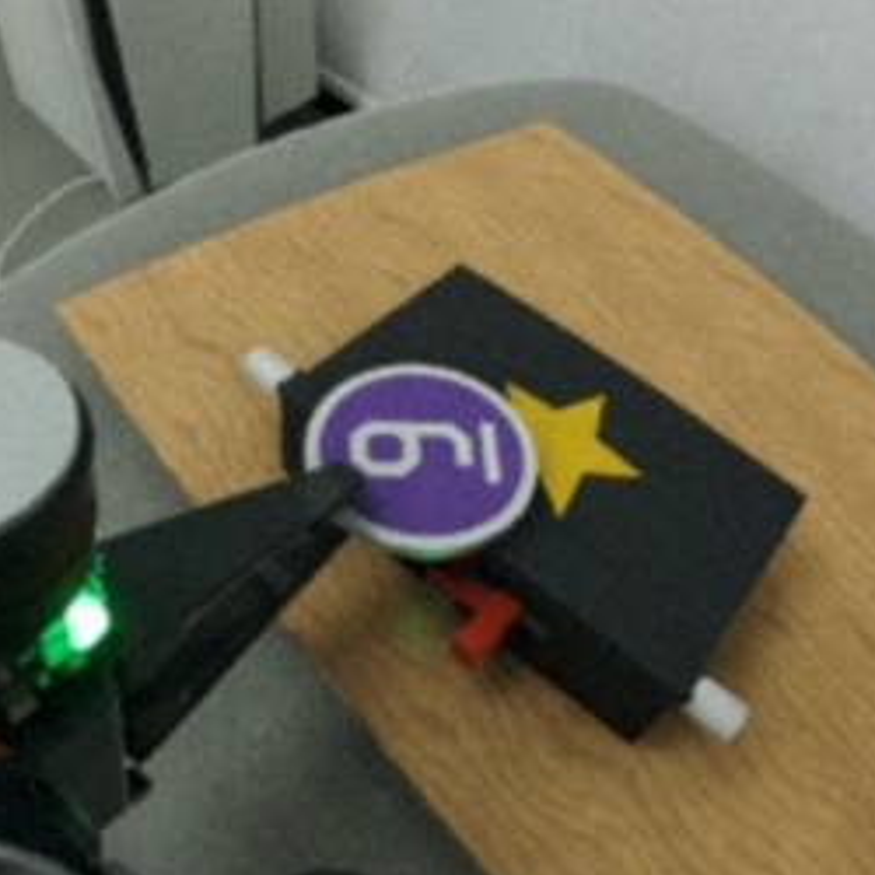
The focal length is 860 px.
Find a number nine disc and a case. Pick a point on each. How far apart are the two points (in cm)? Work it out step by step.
Number nine disc: pixel (439, 435), depth ≈ 23.1 cm
Case: pixel (638, 589), depth ≈ 21.4 cm
Offset in the image plane ≈ 6.5 cm
Depth offset = 23.1 − 21.4 = 1.7 cm
Straight-line distance = √(offset in the image plane² + depth offset²) = √(6.5² + 1.7²) = 6.7 cm
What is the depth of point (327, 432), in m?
0.23
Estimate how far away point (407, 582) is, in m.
0.25
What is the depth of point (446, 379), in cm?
24.3
